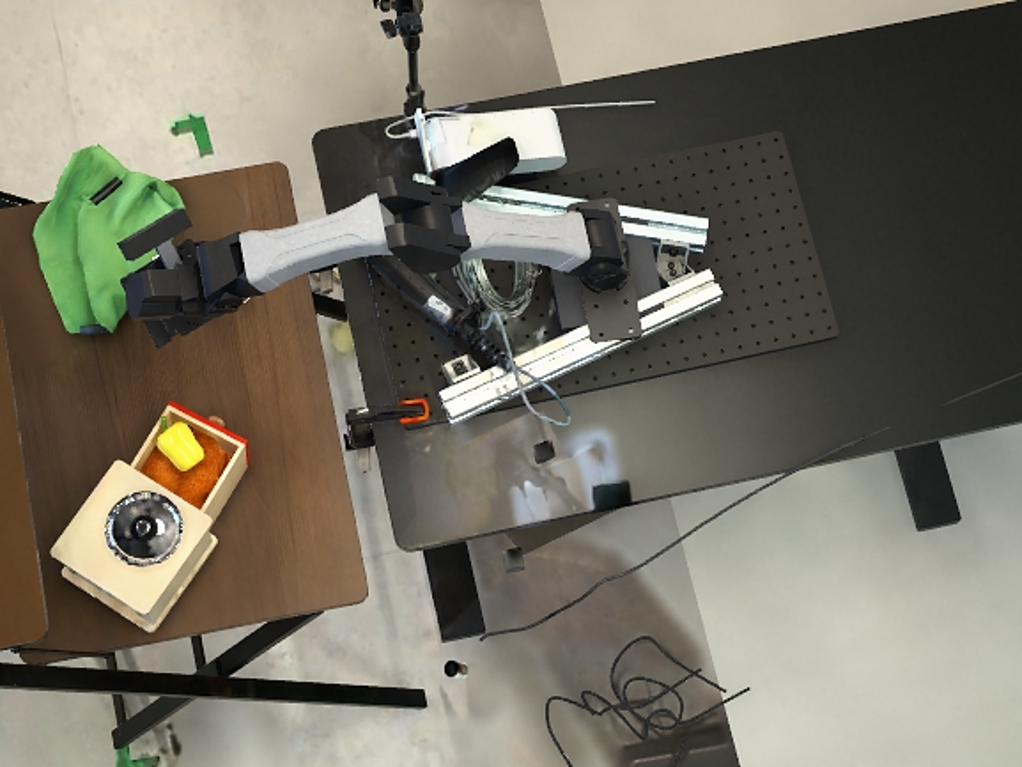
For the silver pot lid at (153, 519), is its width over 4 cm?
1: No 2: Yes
2
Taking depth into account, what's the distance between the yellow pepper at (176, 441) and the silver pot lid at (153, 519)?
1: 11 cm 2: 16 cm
1
